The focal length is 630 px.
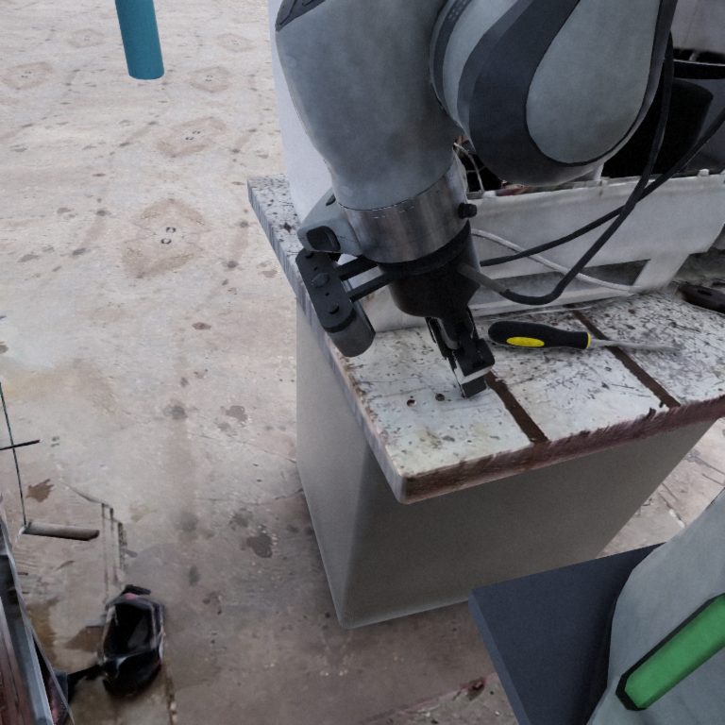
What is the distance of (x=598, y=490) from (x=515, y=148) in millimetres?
834

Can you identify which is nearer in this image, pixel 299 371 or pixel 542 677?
pixel 542 677

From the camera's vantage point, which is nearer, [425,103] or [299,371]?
[425,103]

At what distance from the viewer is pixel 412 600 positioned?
3.978 feet

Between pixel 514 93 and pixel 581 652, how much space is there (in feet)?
0.814

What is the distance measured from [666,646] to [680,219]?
58.2cm

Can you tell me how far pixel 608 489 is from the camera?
3.406 ft

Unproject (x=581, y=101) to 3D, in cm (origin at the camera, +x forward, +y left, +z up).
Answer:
(30.1, -10.4, 12.4)

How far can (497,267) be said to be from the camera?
0.649 meters

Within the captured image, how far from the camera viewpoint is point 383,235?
0.432 m

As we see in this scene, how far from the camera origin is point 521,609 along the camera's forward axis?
26.0 centimetres

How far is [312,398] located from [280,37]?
2.662ft

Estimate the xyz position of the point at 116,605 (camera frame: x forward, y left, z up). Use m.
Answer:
(1.219, 0.473, -0.467)

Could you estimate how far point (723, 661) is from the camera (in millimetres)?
171

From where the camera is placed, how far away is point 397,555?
1.015 meters

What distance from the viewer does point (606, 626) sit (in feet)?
0.827

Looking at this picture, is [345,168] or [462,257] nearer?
[345,168]
